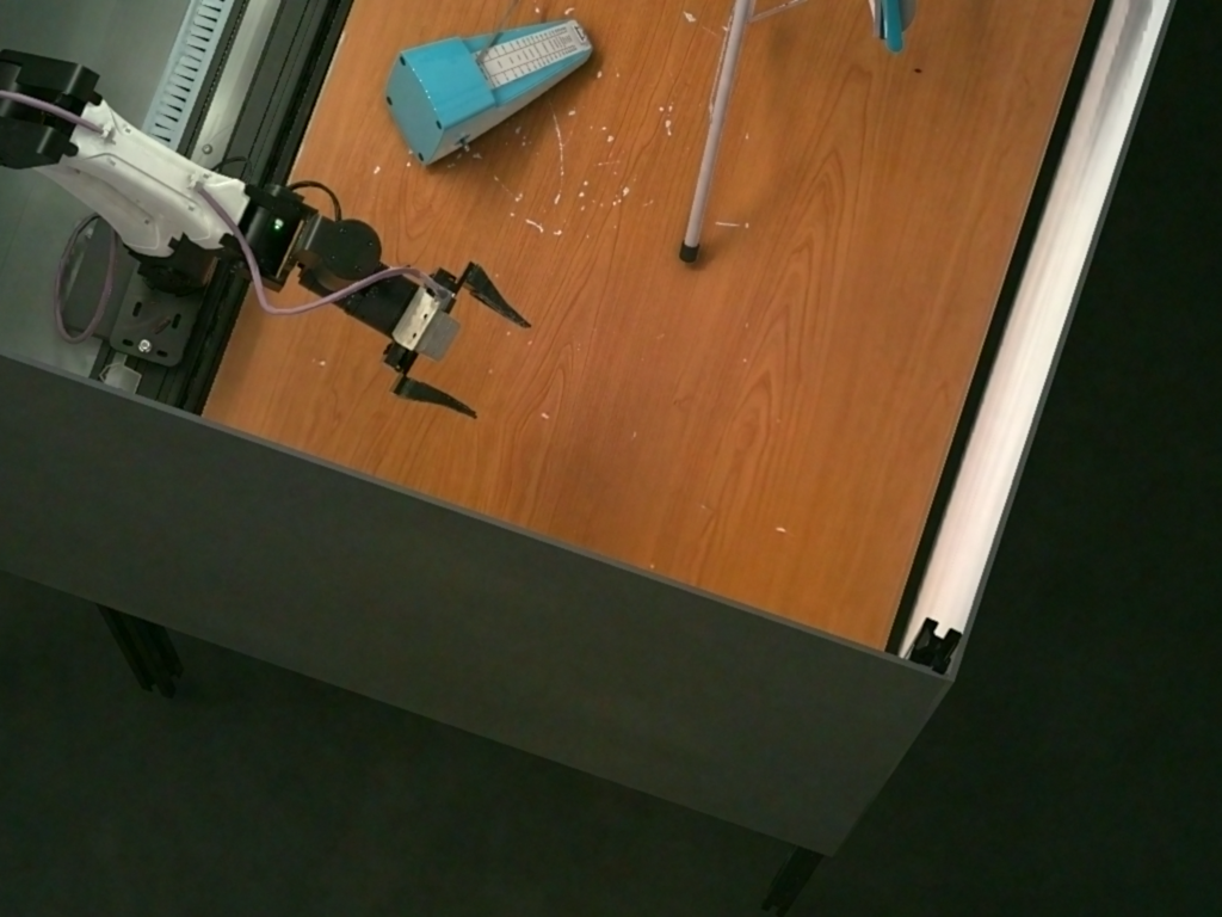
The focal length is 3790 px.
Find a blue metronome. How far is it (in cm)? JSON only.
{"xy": [421, 92], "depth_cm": 367.0}
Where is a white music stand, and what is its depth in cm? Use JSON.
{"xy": [691, 247], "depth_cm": 372.8}
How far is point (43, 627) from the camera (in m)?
4.415
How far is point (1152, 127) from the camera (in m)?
4.597
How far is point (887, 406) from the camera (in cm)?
372.3
